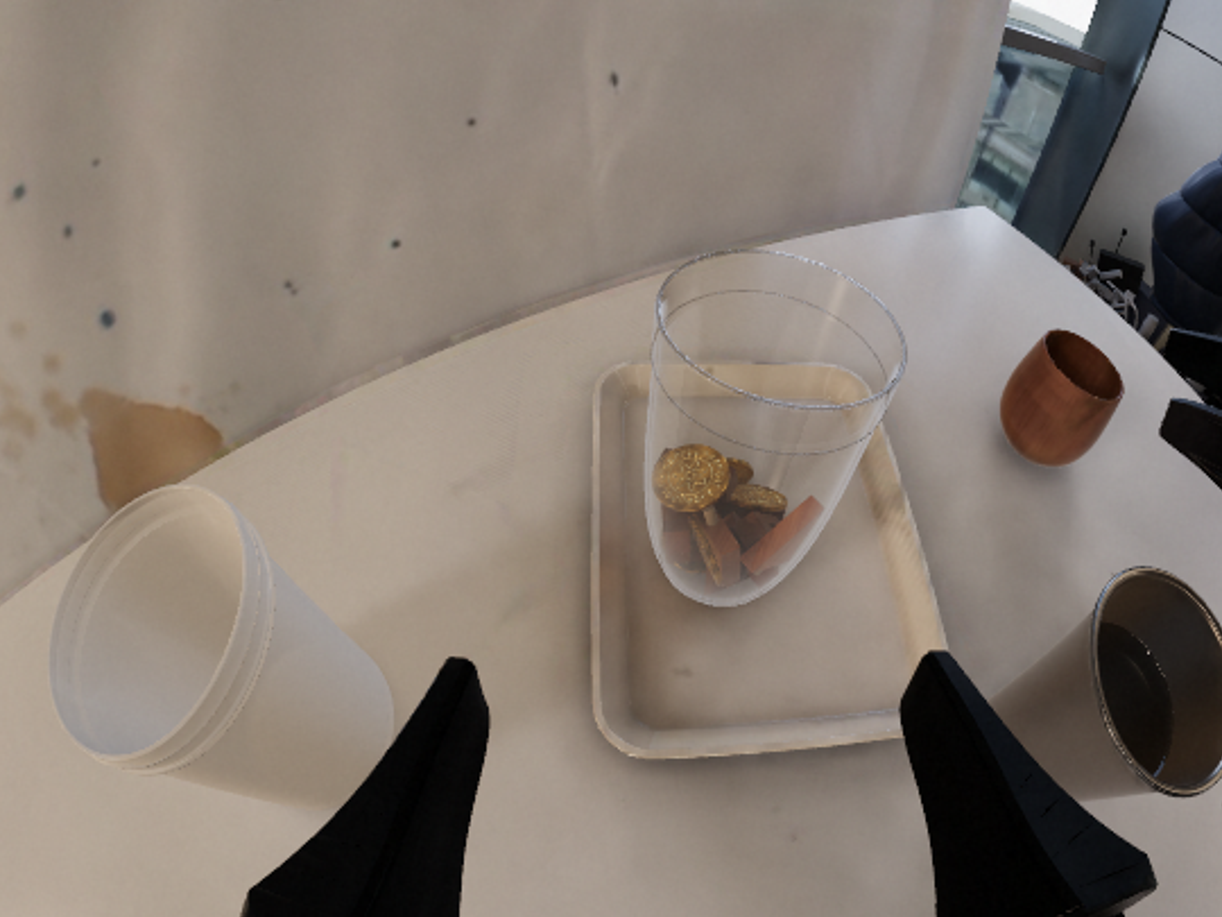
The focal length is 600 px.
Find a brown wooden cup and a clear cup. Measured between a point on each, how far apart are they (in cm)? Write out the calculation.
Brown wooden cup: at (1082, 381), depth ≈ 33.9 cm
Clear cup: at (738, 379), depth ≈ 26.2 cm
Offset in the image plane ≈ 26.7 cm
Depth offset = 33.9 - 26.2 = 7.7 cm
Distance = sqrt(offset in the image plane^2 + depth offset^2) = sqrt(26.7^2 + 7.7^2) = 27.8 cm
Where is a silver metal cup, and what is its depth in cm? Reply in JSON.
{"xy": [1137, 669], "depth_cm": 19.6}
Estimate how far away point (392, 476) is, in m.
0.339
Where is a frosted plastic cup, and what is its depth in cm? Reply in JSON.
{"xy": [218, 616], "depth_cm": 22.5}
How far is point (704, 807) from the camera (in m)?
0.254
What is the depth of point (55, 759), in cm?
22.9
